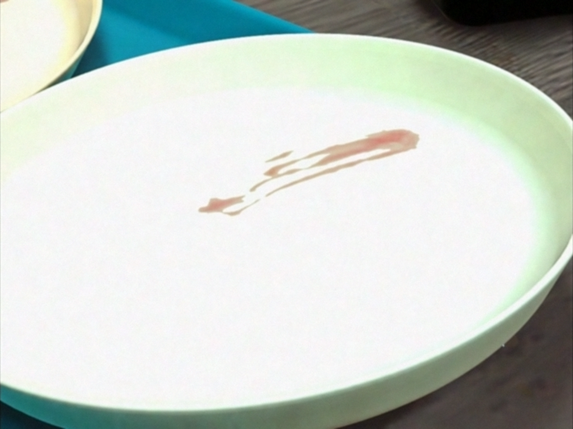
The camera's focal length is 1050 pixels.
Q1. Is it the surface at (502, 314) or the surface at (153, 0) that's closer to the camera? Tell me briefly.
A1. The surface at (502, 314) is nearer the lens.

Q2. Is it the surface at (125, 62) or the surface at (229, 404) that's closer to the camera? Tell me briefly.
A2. The surface at (229, 404) is nearer the lens.

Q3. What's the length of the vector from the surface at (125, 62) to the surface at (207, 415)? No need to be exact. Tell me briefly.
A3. It comes to 18 centimeters.

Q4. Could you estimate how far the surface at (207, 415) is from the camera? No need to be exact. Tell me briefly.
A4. 21 centimeters or so.

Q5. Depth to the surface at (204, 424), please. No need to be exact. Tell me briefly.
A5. That's 21 centimeters.

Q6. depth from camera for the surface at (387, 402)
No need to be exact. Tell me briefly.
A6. About 22 centimeters.

